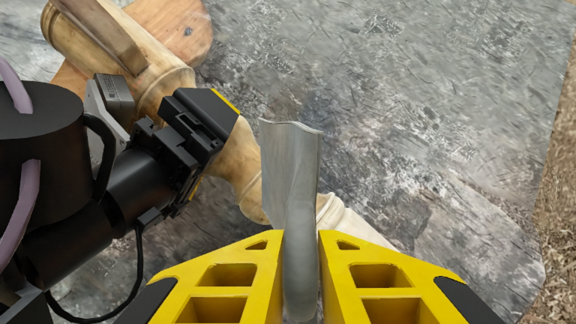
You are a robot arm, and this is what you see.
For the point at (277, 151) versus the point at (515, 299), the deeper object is the point at (515, 299).
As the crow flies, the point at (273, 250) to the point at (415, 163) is 39.0 cm.
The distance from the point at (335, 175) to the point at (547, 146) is 27.9 cm.
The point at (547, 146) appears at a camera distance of 42.9 cm.
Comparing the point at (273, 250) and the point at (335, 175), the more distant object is the point at (335, 175).
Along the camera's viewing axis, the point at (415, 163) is 43.0 cm out.
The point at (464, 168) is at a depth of 42.5 cm.
